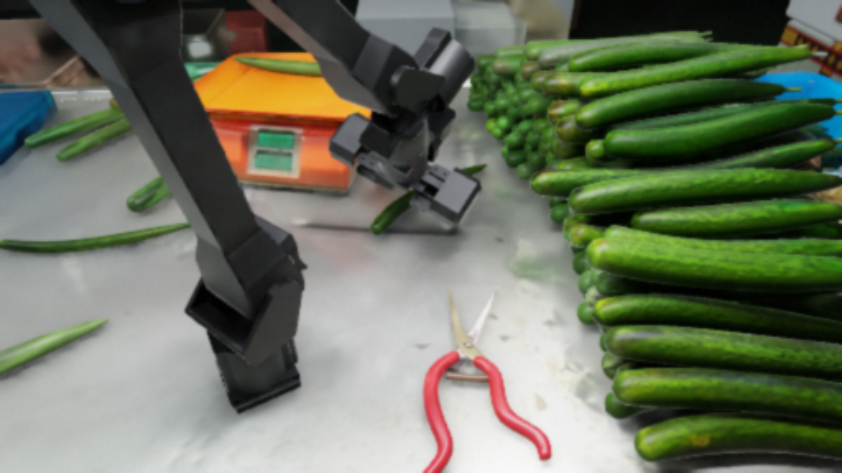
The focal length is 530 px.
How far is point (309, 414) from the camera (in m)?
0.486
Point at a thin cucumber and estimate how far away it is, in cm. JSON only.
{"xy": [402, 206], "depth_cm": 72.4}
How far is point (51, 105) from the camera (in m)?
0.988
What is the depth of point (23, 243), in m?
0.662
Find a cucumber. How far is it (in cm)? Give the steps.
Position in the image: (643, 76)
Edge pixels: (578, 90), (808, 50)
Size in pixels = sqrt((808 - 578)**2 + (90 - 50)**2) = 233 px
Real size ~ 26.6 cm
Depth = focal length * real size / size in pixels = 530 * 26.6 / 233 = 60.5 cm
